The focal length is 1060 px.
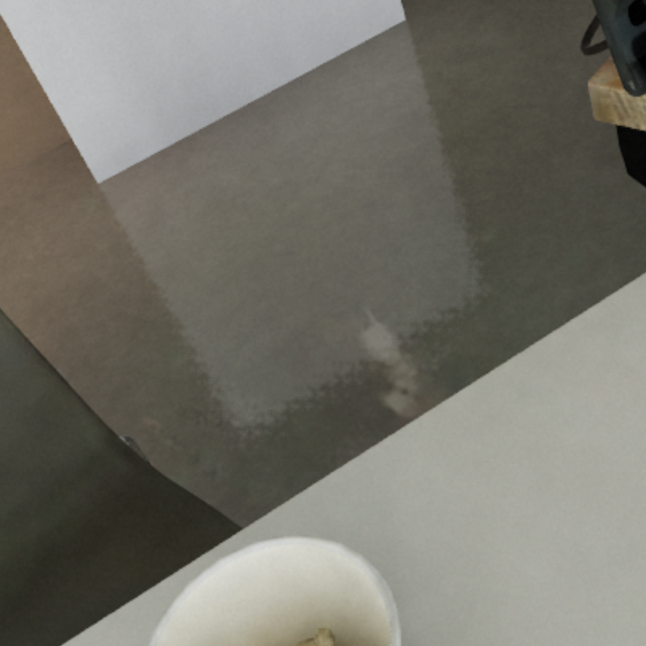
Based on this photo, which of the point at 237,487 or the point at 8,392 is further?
the point at 237,487

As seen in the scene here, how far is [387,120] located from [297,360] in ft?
2.053

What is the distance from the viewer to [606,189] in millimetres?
1731

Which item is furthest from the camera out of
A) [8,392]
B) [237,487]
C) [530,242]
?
[530,242]

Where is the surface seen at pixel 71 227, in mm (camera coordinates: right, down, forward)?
(-502, -191, 2138)

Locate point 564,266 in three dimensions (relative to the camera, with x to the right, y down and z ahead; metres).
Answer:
(0.379, -0.088, 1.636)

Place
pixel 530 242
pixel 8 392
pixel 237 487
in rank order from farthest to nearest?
pixel 530 242 → pixel 237 487 → pixel 8 392

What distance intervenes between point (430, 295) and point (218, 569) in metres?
1.335

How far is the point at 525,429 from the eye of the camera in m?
0.514

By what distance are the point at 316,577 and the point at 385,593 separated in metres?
0.043

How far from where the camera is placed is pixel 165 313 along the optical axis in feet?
6.097

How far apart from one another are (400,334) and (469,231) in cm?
24.4

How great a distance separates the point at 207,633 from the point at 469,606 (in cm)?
13.2

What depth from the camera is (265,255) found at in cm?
188.6

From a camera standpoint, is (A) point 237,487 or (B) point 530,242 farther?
(B) point 530,242

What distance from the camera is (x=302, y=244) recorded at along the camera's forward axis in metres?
1.877

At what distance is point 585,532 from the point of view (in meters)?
0.465

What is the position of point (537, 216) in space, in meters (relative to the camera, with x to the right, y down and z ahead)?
(0.357, -0.177, 1.737)

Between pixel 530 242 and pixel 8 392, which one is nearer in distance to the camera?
pixel 8 392

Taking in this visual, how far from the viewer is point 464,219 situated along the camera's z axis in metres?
1.787

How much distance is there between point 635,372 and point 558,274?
113.6 centimetres

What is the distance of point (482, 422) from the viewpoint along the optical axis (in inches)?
20.69

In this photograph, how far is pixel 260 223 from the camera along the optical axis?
6.423 feet
